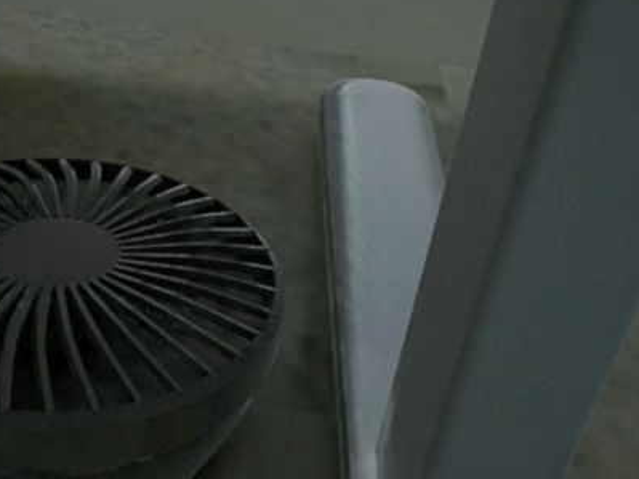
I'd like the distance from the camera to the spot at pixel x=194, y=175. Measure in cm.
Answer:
68.6 cm
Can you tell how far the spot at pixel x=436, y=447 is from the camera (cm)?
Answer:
38.1 cm
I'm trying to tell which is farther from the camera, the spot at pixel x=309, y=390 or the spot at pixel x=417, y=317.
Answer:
the spot at pixel x=309, y=390
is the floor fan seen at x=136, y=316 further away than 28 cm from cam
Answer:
yep
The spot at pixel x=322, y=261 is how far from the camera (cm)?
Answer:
64.0 cm
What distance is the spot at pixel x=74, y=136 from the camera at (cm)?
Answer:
69.9 cm
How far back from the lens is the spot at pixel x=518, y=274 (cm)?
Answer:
32.8 cm
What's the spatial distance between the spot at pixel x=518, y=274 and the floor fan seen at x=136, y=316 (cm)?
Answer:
18.3 cm
